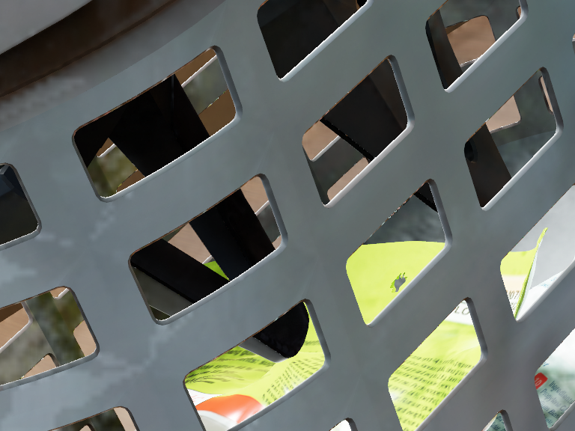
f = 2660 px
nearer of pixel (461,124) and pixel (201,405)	pixel (461,124)
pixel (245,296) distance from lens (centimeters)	40.2
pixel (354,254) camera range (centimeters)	70.3
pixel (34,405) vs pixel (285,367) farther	pixel (285,367)
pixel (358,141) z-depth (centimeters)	49.1
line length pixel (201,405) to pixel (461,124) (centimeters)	23.9
